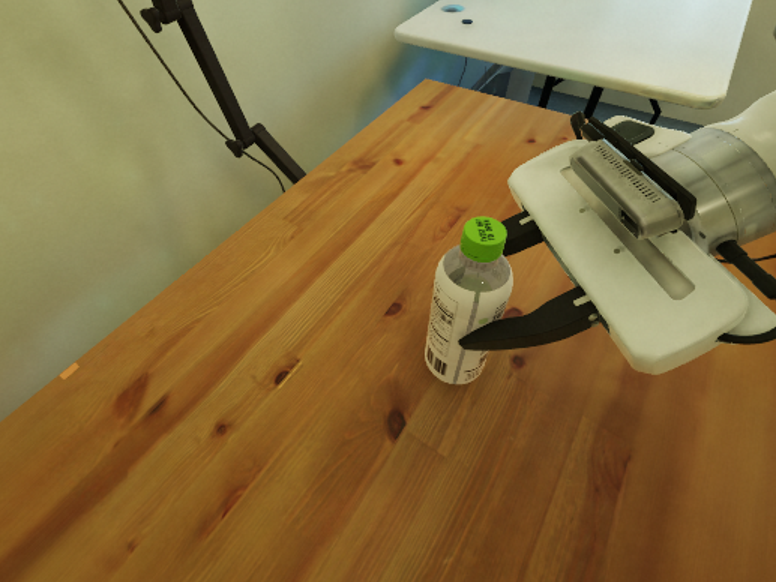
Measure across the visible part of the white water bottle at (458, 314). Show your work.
Real size ≈ 5.1 cm
Edge pixels: (431, 309), (492, 322)
Size in pixels = sqrt((492 - 431)^2 + (322 - 309)^2) = 62 px
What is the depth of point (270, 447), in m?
0.400
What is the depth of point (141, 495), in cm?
37.8
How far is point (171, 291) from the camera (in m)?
0.541
